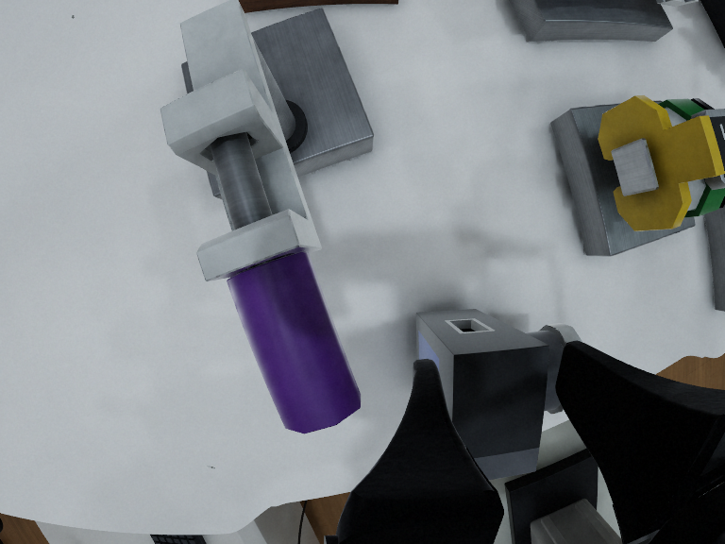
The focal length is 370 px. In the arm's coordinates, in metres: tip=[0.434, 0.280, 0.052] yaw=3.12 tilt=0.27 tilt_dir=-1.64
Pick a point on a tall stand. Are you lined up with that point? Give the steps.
Tall stand: pixel (287, 80)
Where the gripper would land: (492, 367)
Gap right in the image: about -0.076 m
Gap up in the image: about 0.132 m
Image right, in the arm's axes = (cos(yaw), sin(yaw)) = (cos(3.12), sin(3.12)) = (-1.000, 0.022)
Image up, in the arm's axes = (-sin(yaw), cos(yaw)) = (-0.022, -1.000)
Move = gap right * image right + gap up * image up = -0.076 * (-1.000, 0.022) + 0.132 * (-0.022, -1.000) = (0.073, -0.134) m
Target = tip + move = (0.434, 0.280) + (0.073, -0.134) = (0.507, 0.146) m
Distance to move = sqrt(0.073^2 + (-0.134)^2) = 0.153 m
Lined up (within 0.02 m)? 0.153 >= 0.02, so no
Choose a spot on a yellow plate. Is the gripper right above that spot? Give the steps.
Yellow plate: pixel (629, 120)
Where the gripper would land: (492, 367)
Gap right in the image: about 0.076 m
Gap up in the image: about 0.096 m
Image right, in the arm's axes = (cos(yaw), sin(yaw)) = (cos(3.12), sin(3.12)) = (-1.000, 0.022)
Image up, in the arm's axes = (-sin(yaw), cos(yaw)) = (-0.022, -1.000)
Move = gap right * image right + gap up * image up = 0.076 * (-1.000, 0.022) + 0.096 * (-0.022, -1.000) = (-0.078, -0.094) m
Target = tip + move = (0.434, 0.280) + (-0.078, -0.094) = (0.356, 0.186) m
Distance to move = sqrt((-0.078)^2 + (-0.094)^2) = 0.122 m
Lined up (within 0.02 m)? 0.122 >= 0.02, so no
